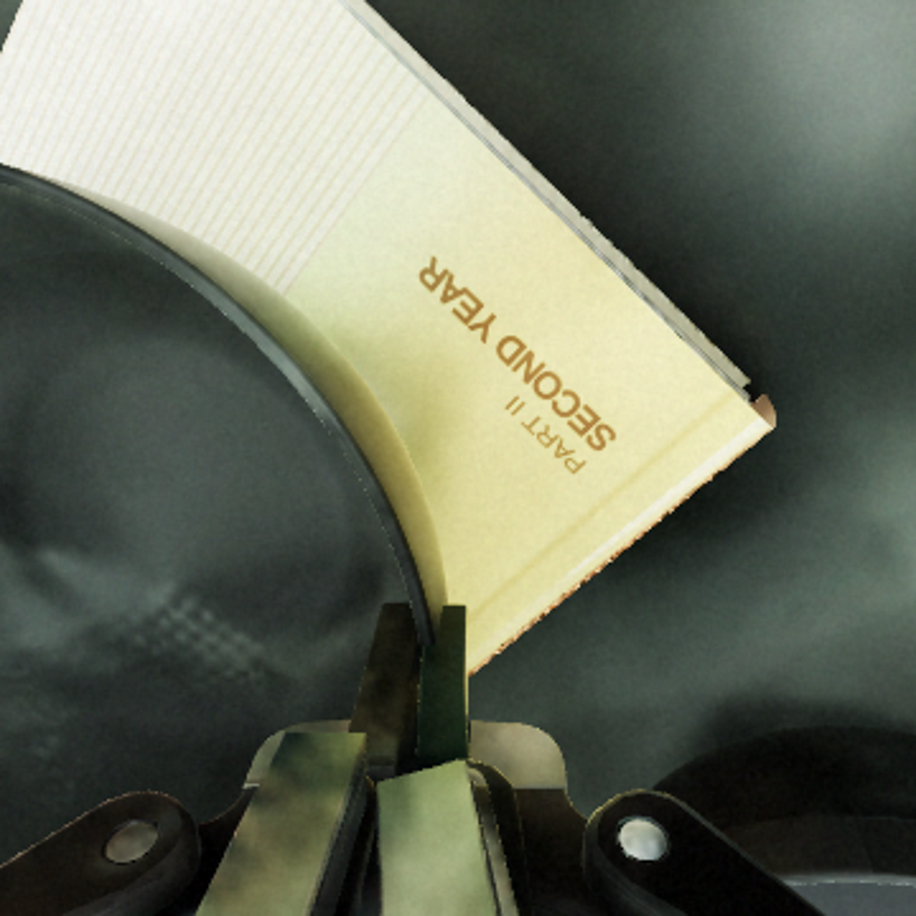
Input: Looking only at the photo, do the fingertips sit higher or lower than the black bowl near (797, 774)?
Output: higher
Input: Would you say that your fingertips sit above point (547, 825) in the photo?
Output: yes
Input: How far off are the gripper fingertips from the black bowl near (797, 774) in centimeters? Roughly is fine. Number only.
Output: 10
